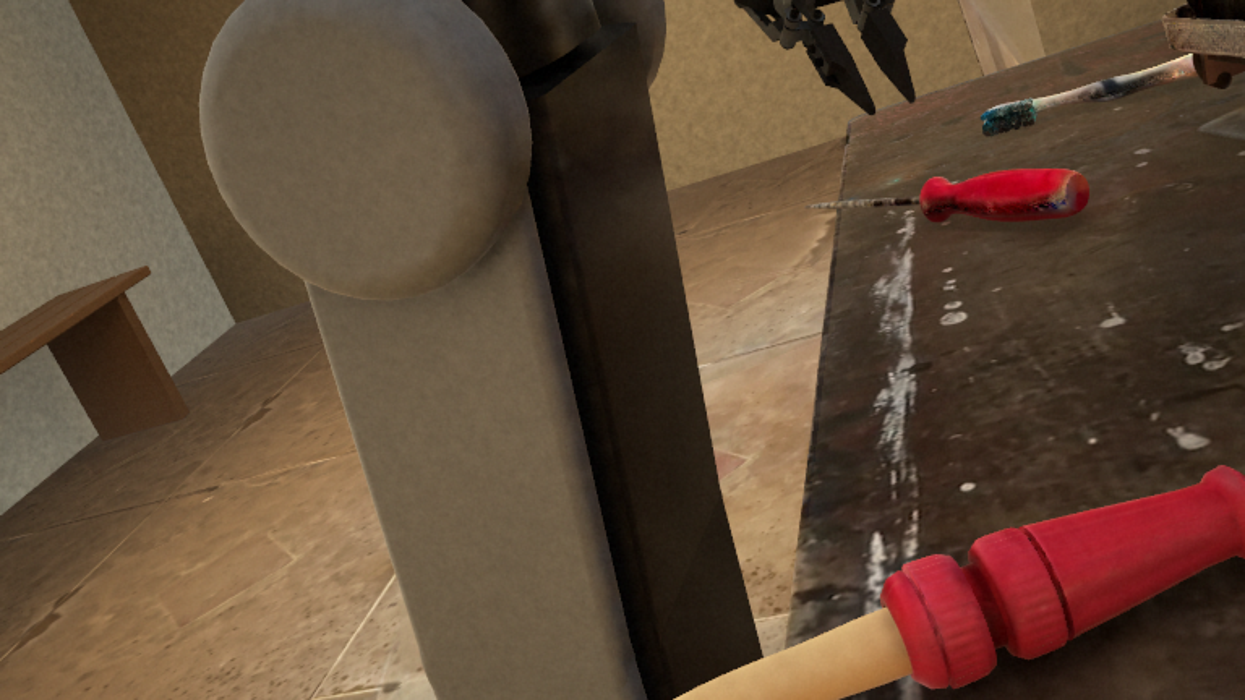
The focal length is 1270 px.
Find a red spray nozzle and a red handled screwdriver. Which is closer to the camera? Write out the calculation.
Red spray nozzle: at (1129, 540), depth ~ 32.3 cm
Red handled screwdriver: at (1005, 204), depth ~ 61.0 cm
Depths: 32.3 < 61.0
Closer: red spray nozzle
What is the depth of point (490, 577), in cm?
64.2
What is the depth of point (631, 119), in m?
0.66
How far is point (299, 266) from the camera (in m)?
0.55
